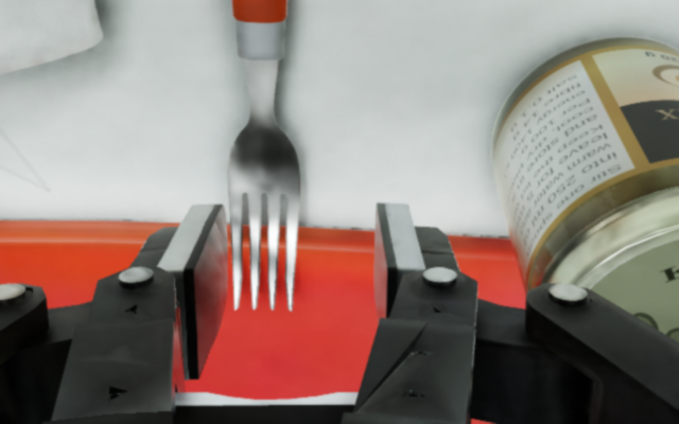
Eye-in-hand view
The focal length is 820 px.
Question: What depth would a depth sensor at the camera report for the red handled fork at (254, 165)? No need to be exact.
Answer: Roughly 27 cm.

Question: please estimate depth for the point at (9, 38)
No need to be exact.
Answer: Roughly 22 cm.

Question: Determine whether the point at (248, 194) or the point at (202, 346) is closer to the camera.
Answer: The point at (202, 346).

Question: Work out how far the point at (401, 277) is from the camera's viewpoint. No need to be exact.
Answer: Roughly 13 cm.

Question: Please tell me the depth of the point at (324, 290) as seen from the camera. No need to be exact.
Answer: Roughly 29 cm.

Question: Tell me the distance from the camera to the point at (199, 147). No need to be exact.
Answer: Roughly 27 cm.

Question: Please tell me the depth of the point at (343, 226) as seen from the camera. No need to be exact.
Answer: Roughly 29 cm.

